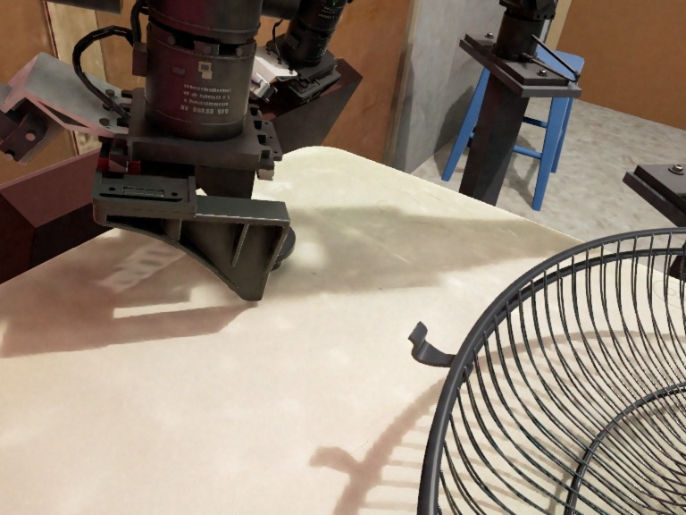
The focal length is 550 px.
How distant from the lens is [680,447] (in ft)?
1.01

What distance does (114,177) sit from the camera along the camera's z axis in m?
0.29

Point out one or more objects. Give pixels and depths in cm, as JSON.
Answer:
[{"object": "black wire grille", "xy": [431, 477], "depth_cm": 19.0}]

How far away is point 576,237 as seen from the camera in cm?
181.6

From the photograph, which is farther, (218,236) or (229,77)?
(218,236)

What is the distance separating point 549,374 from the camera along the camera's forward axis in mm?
344

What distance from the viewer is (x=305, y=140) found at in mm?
949

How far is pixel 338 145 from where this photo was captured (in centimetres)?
144.8

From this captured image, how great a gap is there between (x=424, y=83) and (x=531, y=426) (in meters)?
1.65

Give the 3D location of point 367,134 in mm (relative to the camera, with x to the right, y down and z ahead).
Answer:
(70, -352, 1576)

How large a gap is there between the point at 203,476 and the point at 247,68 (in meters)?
0.21

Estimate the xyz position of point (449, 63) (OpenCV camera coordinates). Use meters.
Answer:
(0.376, -0.684, 1.934)

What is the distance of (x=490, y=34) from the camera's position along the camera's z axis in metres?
0.92

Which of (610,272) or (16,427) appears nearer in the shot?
(16,427)

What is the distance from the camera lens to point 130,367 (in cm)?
31.5

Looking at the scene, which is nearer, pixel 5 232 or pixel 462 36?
pixel 5 232

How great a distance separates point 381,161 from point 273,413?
1502 mm

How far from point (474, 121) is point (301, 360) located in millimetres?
1711
